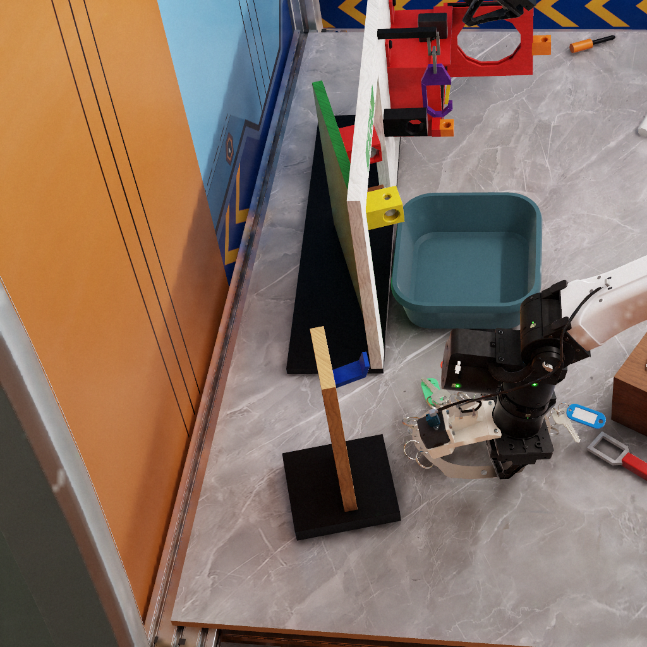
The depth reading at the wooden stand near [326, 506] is 1.76 m.
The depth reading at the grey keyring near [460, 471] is 1.74 m.
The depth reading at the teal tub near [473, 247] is 2.04 m.
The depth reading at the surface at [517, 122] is 2.20 m.
